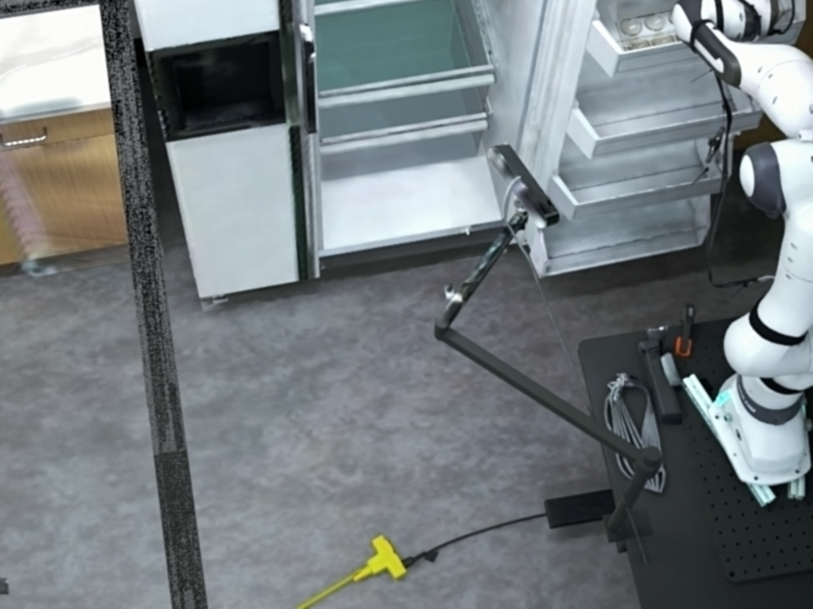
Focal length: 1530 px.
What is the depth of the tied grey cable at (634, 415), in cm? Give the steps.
True size ~ 9.7 cm
Edge pixels: (606, 422), (653, 412)
Size in pixels = sqrt((653 - 606)**2 + (422 - 412)**2) = 48 px
Distance = focal length * true size / size in pixels = 1530 * 9.7 / 48 = 309.2 cm
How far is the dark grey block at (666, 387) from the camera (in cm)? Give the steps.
True size ~ 16.0 cm
Edge pixels: (652, 341), (677, 421)
Size in pixels = sqrt((677 - 652)**2 + (421 - 341)**2) = 84 px
Distance = focal length * true size / size in pixels = 1530 * 16.0 / 84 = 291.4 cm
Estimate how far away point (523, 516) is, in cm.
383.0
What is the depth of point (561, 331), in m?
4.067
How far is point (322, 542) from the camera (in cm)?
380.1
